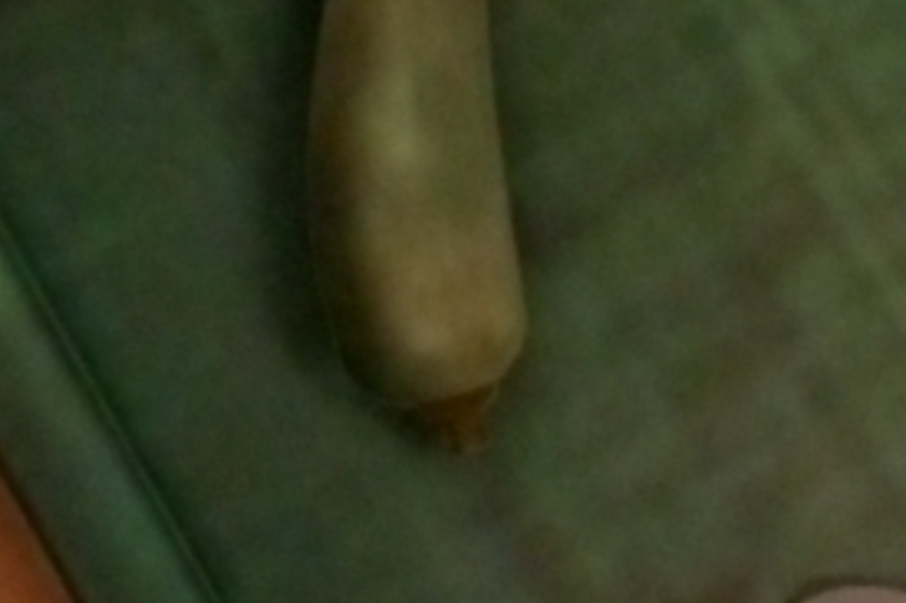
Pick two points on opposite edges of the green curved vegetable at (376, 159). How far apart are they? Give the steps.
True size ≈ 3.1 cm
Edges: (307, 165), (500, 149)
Size in the image = √((500 - 307)² + (165 - 149)²) = 194 px
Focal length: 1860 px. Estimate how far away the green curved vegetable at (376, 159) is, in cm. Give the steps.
Distance from the camera = focal length × true size / size in the image = 1860 × 3.1 / 194 = 29.7 cm
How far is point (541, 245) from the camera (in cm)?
32.2
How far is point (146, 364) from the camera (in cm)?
30.9
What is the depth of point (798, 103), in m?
0.334
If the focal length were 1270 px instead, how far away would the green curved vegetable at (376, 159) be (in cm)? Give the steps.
Distance from the camera = focal length × true size / size in the image = 1270 × 3.1 / 194 = 20.3 cm
